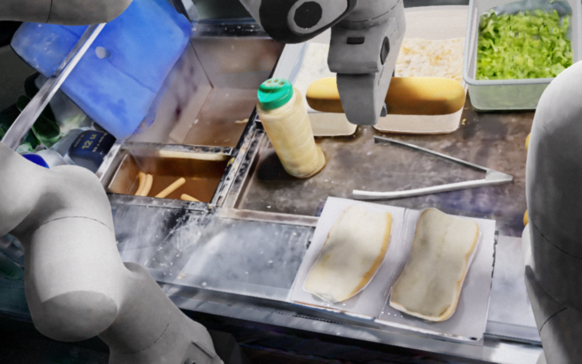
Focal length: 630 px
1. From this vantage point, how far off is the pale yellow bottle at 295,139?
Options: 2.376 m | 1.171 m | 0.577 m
1.171 m
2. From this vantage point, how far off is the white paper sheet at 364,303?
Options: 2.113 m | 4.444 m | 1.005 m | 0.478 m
1.005 m
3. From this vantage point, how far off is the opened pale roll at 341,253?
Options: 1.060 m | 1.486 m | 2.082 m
1.060 m
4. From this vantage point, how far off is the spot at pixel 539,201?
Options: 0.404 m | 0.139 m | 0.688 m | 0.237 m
0.404 m
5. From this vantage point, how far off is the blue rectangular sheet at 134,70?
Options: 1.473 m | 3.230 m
1.473 m
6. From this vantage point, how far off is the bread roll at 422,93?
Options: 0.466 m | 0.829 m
0.829 m
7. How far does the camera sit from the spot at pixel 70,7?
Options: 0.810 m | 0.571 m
0.571 m
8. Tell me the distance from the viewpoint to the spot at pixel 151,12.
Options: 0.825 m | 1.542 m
1.542 m
